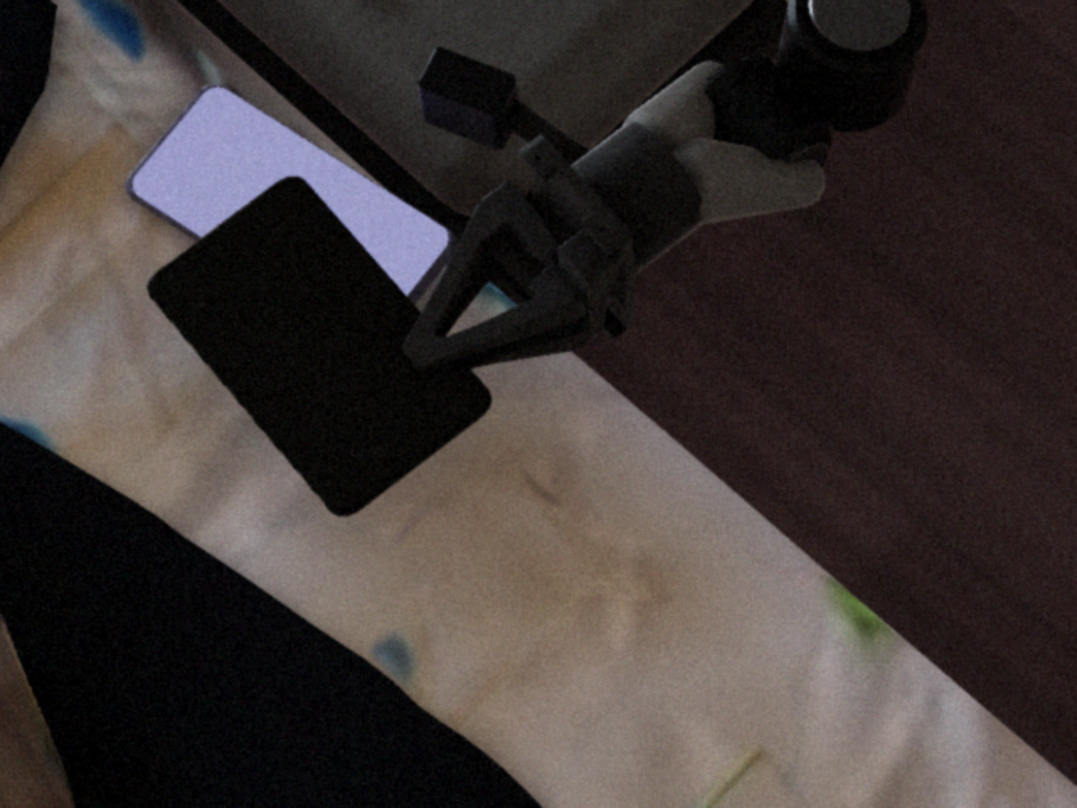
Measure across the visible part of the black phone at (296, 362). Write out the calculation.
Physical size: about 8.9 cm
Opposite edges: (242, 408), (393, 281)
Apparent size = sqrt((393 - 242)^2 + (408 - 281)^2) = 197 px
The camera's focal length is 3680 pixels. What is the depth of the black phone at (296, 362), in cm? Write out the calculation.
Distance = focal length * physical size / apparent size = 3680 * 8.9 / 197 = 166.3 cm
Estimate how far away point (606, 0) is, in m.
2.037
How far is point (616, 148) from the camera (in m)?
1.645
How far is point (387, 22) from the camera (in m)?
2.040
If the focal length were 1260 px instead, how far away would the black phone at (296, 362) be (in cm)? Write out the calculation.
Distance = focal length * physical size / apparent size = 1260 * 8.9 / 197 = 56.9 cm
